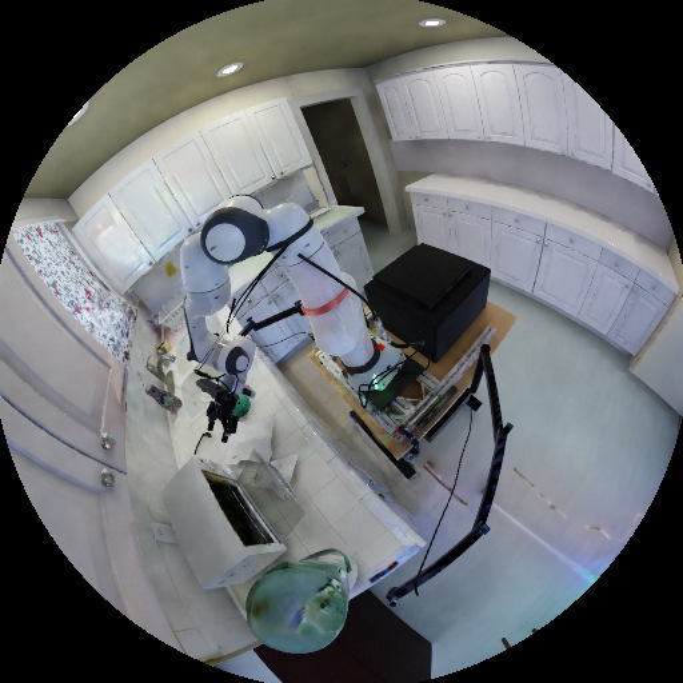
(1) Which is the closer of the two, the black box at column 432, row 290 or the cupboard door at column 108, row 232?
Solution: In the comparison between the black box at column 432, row 290 and the cupboard door at column 108, row 232, the closer to the camera is the black box.
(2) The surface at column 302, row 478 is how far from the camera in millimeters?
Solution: The distance from the camera to the surface at column 302, row 478 is 663 millimeters.
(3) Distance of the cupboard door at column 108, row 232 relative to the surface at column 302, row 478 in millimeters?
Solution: Going straight from the surface at column 302, row 478 to the cupboard door at column 108, row 232 covers 1936 millimeters.
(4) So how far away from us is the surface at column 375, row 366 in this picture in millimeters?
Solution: The camera sees the surface at column 375, row 366 at a depth of 762 millimeters.
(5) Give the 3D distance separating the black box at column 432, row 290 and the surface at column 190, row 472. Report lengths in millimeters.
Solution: A straight line from the black box at column 432, row 290 to the surface at column 190, row 472 would be 982 millimeters long.
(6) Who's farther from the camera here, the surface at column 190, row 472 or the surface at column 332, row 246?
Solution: Of the surface at column 190, row 472 and the surface at column 332, row 246, the more distant from the viewpoint is the surface at column 332, row 246.
